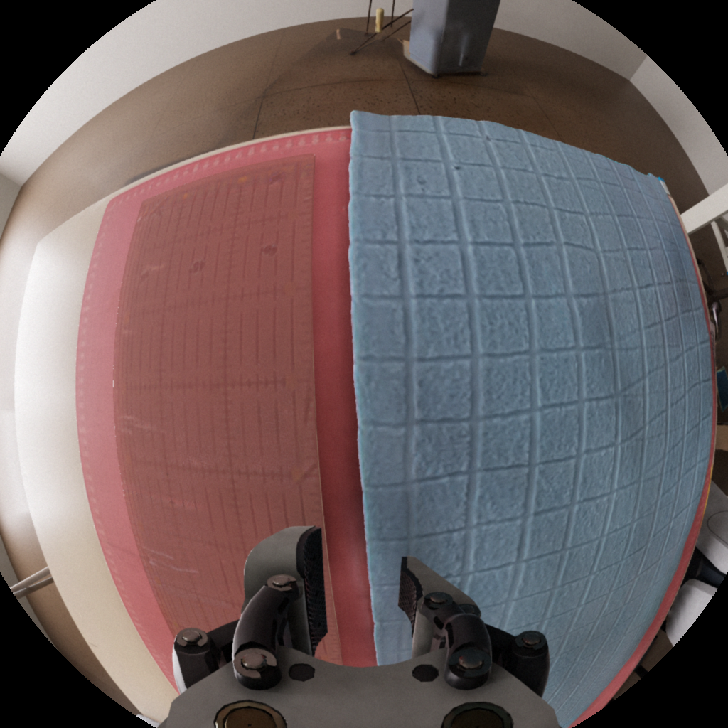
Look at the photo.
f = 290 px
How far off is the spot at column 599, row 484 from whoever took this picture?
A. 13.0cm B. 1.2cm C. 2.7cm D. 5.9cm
A

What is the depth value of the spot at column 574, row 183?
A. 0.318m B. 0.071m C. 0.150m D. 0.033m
C

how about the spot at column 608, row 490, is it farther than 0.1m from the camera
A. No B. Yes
B

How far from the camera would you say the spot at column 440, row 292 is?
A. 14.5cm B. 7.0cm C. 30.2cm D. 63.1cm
A

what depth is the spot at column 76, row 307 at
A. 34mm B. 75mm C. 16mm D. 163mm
D

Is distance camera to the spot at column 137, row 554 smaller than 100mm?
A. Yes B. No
B

